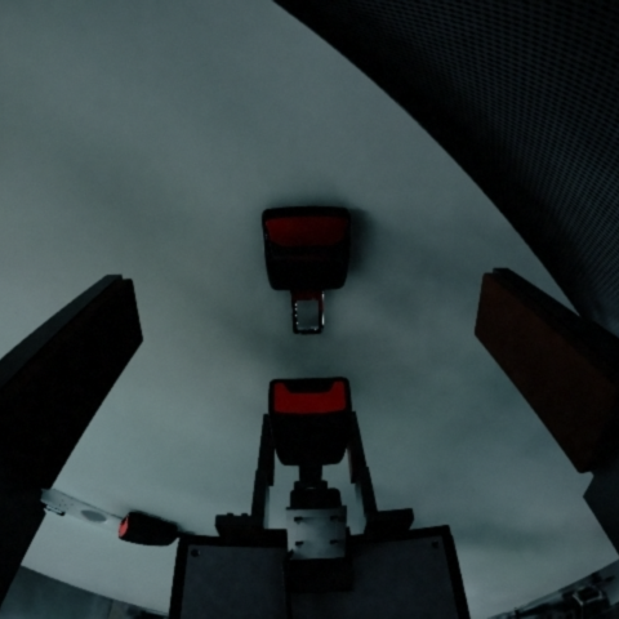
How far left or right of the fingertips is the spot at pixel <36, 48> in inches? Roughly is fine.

Left: 6 inches.

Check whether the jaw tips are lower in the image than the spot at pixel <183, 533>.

No.

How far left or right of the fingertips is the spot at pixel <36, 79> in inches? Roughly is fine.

Left: 6 inches.

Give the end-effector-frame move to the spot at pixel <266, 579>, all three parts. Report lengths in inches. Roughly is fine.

Left: 1 inch, then down: 6 inches, then forward: 1 inch.

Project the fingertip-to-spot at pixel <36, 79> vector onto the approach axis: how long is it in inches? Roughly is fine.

5 inches.

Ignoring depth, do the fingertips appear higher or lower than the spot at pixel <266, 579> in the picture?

In the picture, the fingertips appear higher than the spot at pixel <266, 579>.

